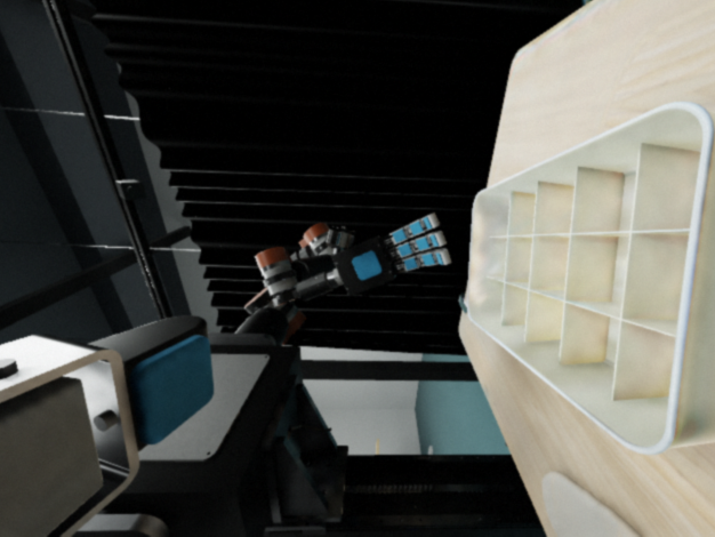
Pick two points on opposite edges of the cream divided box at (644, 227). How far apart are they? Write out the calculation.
Real span: about 20.3 cm
Opposite edges: (609, 434), (665, 104)
Apparent span = sqrt((665 - 609)^2 + (434 - 104)^2) = 335 px
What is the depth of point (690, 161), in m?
0.181
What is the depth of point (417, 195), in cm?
170.1
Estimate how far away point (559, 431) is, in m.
0.317
